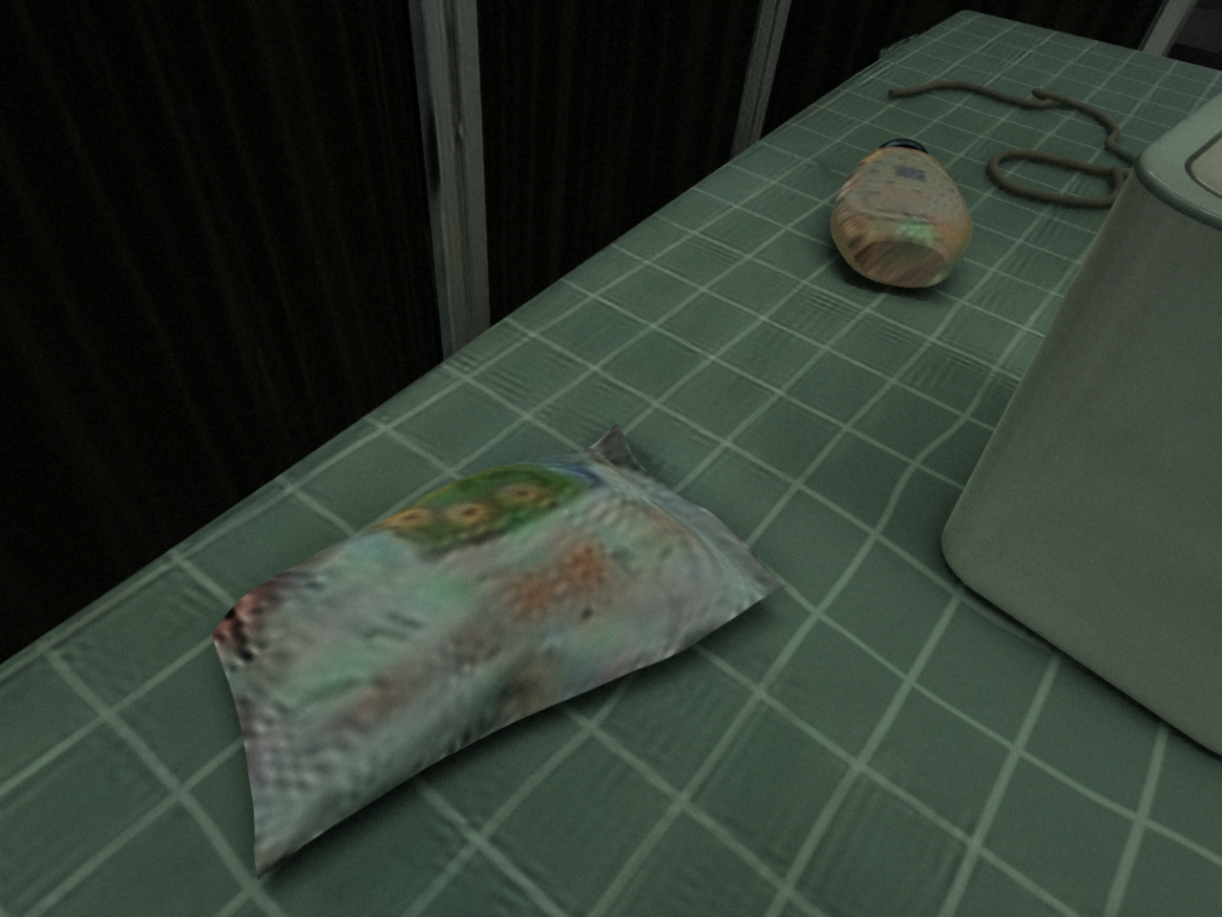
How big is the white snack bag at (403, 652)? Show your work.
Physical size: about 17.1 cm
Endpoints: (243, 739), (687, 500)
Size in the image = sqrt((687 - 243)^2 + (739 - 500)^2) = 504 px
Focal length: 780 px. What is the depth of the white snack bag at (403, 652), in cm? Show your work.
Distance = focal length * physical size / size in the image = 780 * 17.1 / 504 = 26.5 cm
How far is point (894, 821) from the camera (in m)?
0.247
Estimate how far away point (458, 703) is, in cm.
23.7
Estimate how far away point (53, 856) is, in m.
0.225
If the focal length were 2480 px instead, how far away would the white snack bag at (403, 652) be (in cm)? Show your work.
Distance = focal length * physical size / size in the image = 2480 * 17.1 / 504 = 84.1 cm
